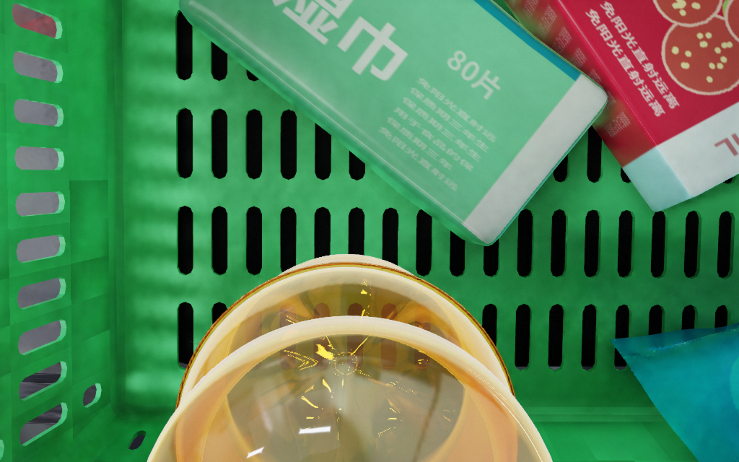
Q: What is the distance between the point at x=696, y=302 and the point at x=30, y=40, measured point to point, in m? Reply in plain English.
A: Going straight from the point at x=696, y=302 to the point at x=30, y=40 covers 0.229 m.
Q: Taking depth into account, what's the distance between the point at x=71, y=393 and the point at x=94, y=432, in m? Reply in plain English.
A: The Euclidean distance from the point at x=71, y=393 to the point at x=94, y=432 measures 0.021 m.
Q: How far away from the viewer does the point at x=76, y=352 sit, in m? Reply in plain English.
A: The estimated depth of the point at x=76, y=352 from the camera is 0.254 m.
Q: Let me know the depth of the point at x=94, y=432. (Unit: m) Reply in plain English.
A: The z-distance from the camera to the point at x=94, y=432 is 0.265 m.
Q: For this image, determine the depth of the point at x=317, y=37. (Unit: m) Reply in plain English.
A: The depth of the point at x=317, y=37 is 0.236 m.
